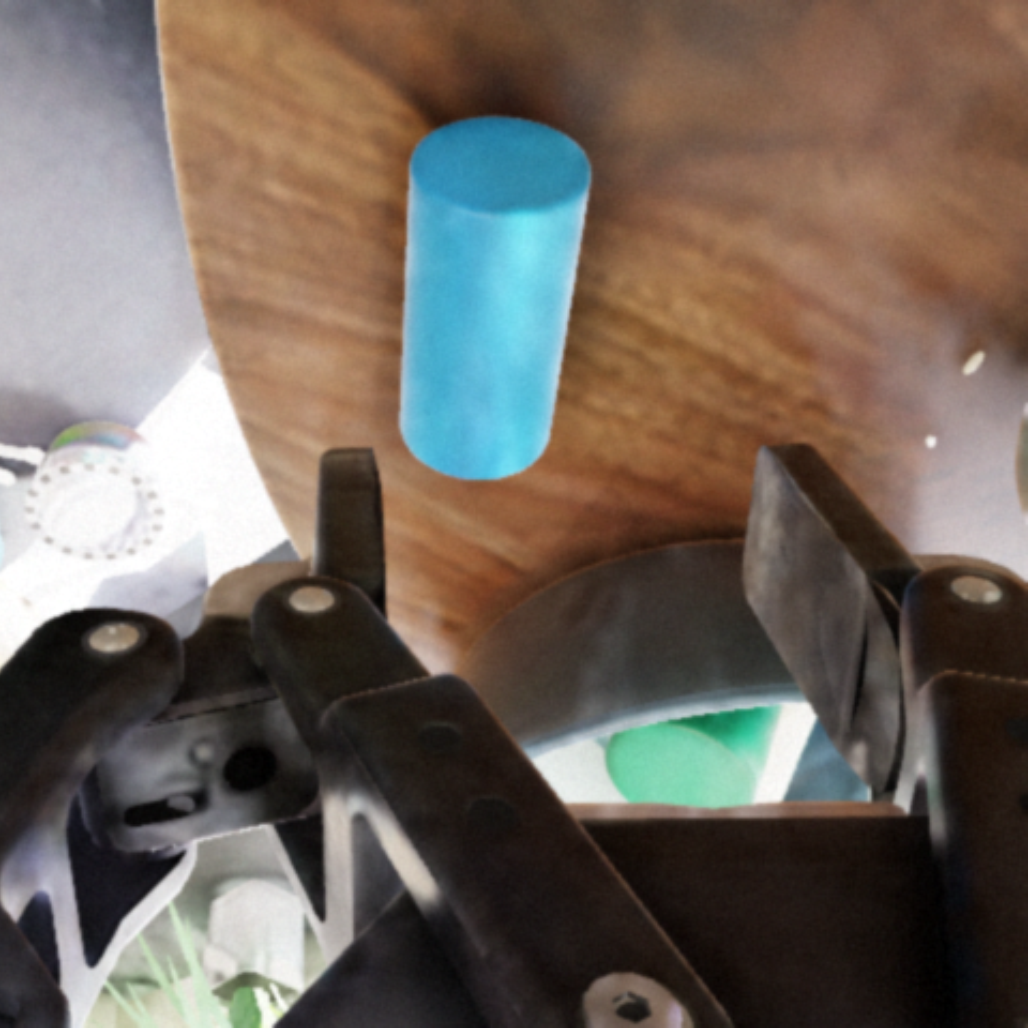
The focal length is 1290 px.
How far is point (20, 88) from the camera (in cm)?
98.5
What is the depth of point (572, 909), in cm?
8.0
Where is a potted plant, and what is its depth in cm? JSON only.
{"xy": [247, 919], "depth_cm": 141.9}
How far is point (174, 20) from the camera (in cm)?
20.5
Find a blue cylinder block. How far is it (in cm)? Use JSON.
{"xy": [472, 260], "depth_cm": 20.6}
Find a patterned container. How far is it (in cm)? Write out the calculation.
Position in the image: (86, 506)
Edges: (28, 491), (162, 491)
Span in the image = 162 - 28 = 134 px
Physical span ≈ 12.4 cm
Depth = focal length × physical span / span in the image = 1290 × 12.4 / 134 = 119.4 cm
